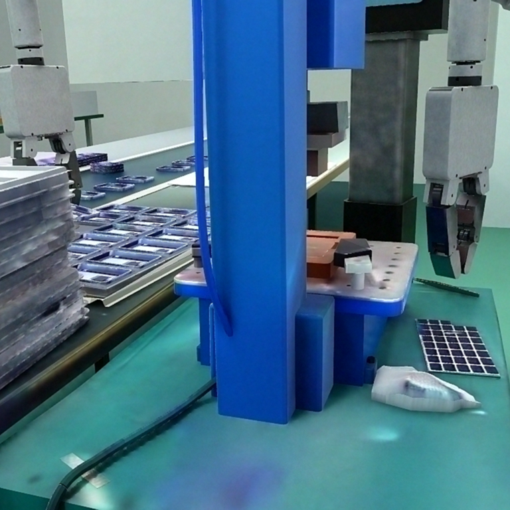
| longest side of the white rag | 11 centimeters |
